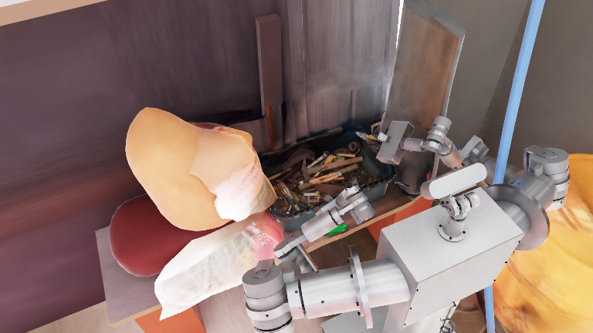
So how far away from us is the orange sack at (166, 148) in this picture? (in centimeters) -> 139 centimetres or so.
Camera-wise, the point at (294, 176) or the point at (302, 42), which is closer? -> Pretty sure it's the point at (302, 42).
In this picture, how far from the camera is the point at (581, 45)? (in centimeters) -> Approximately 197 centimetres.
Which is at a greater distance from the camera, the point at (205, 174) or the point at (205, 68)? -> The point at (205, 68) is deeper.
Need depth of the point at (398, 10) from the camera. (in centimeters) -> I'd estimate 183 centimetres.
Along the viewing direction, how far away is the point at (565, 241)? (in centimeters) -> About 163 centimetres from the camera.
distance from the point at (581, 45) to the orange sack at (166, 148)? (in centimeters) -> Approximately 187 centimetres.
